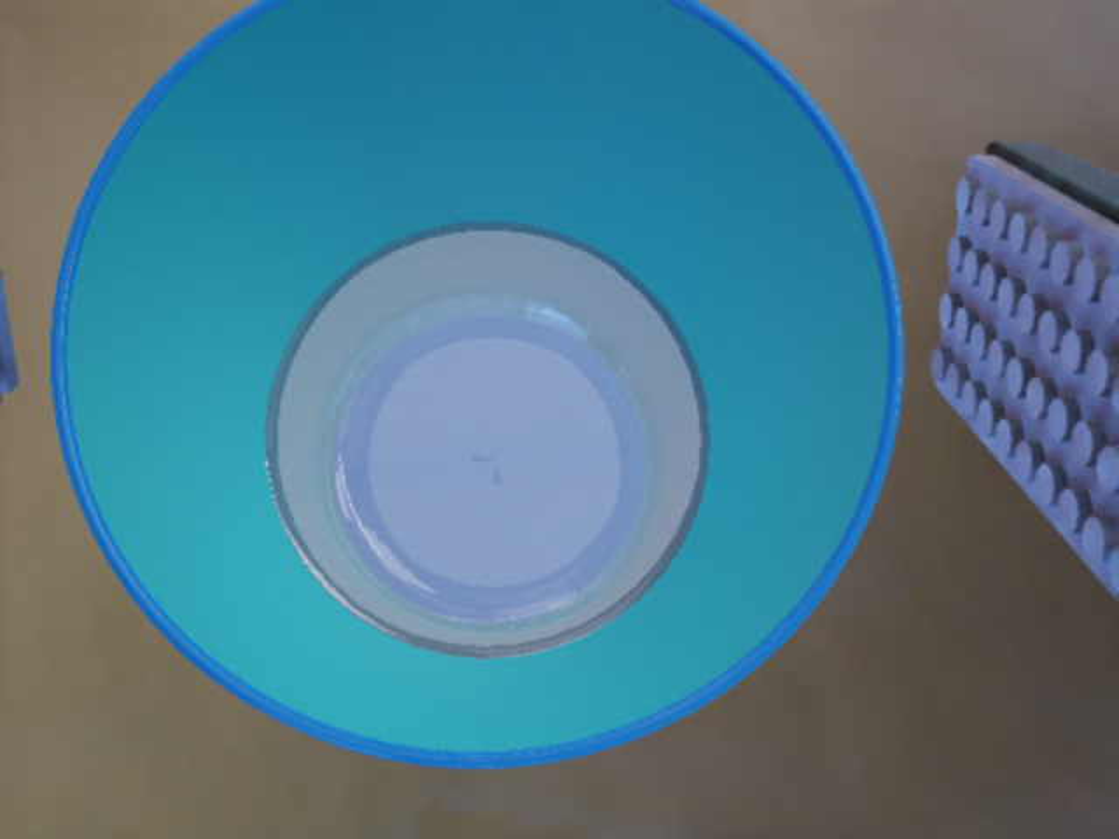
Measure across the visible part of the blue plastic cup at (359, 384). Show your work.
Real span ≈ 7.7 cm
Endpoints: (51, 384), (901, 384)
Span in the image = 901 - 51 = 850 px
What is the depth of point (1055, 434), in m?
0.089
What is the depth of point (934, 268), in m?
0.205
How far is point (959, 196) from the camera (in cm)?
10.8
